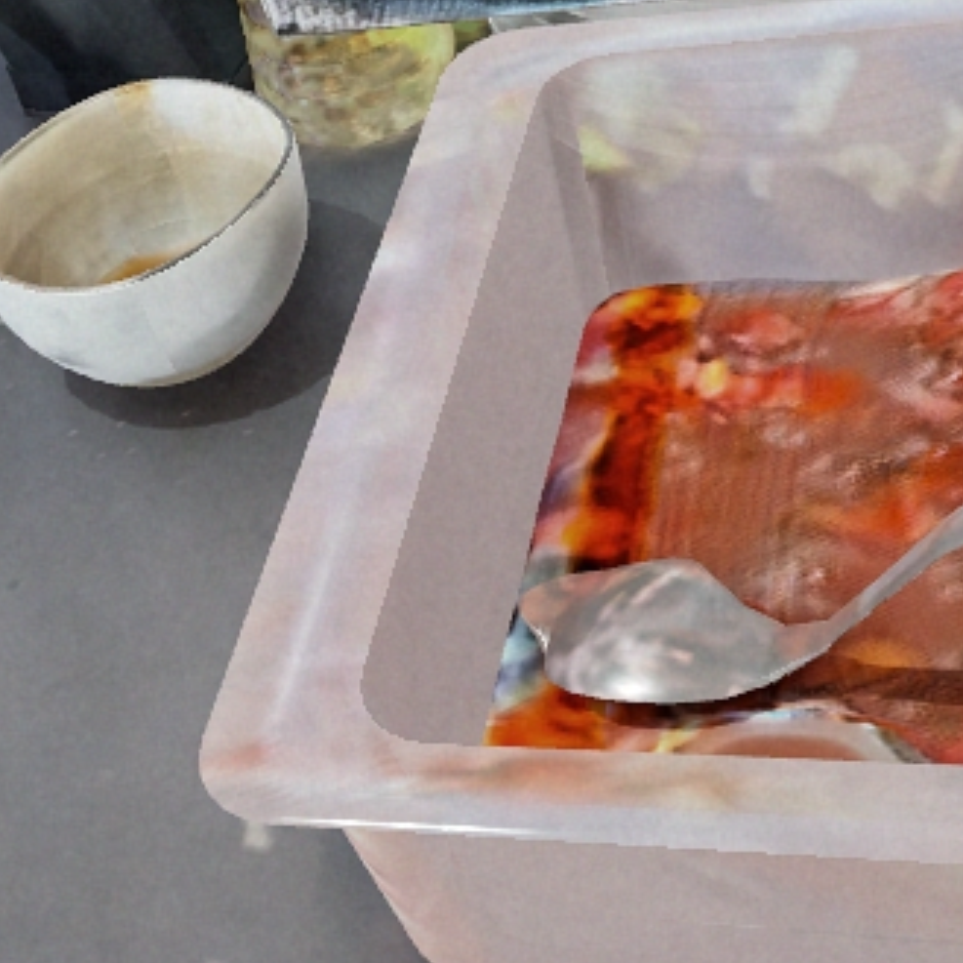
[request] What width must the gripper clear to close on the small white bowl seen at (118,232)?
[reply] 11.4 cm
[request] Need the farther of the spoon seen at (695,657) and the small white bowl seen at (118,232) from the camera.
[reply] the small white bowl
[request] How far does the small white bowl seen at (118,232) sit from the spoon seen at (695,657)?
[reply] 32.3 cm
